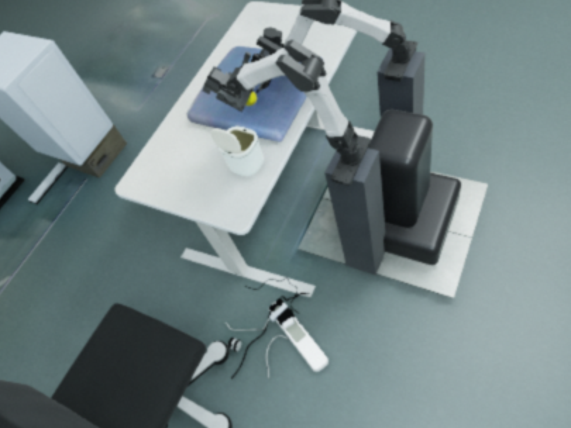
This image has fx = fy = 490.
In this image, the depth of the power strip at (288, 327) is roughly 2.1 m.
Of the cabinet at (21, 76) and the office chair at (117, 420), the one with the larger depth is the cabinet.
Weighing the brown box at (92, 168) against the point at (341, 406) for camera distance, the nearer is the point at (341, 406).
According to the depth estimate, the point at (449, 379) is 1.9 m from the camera.
